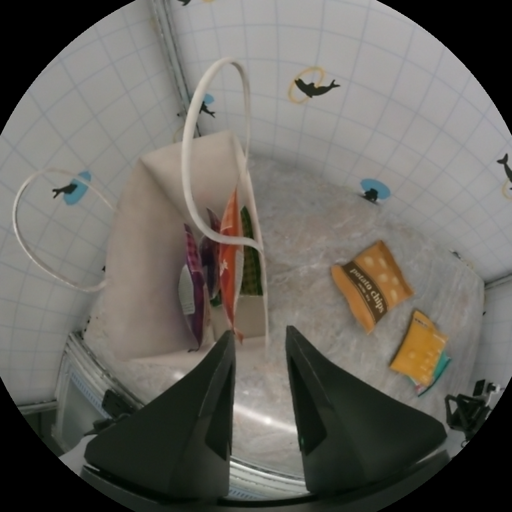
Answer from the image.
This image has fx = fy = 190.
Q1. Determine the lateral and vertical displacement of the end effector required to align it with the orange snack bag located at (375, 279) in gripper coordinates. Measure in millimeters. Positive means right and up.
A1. 246, -100

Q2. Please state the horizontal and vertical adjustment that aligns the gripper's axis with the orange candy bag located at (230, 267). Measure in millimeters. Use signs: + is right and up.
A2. -23, 0

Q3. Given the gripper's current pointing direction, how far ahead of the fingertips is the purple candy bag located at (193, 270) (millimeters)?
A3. 118

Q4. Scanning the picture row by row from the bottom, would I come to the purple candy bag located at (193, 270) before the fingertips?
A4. no

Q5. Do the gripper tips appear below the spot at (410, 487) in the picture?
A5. no

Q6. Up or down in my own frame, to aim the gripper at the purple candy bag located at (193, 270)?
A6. down

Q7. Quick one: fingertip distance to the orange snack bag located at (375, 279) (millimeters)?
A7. 352

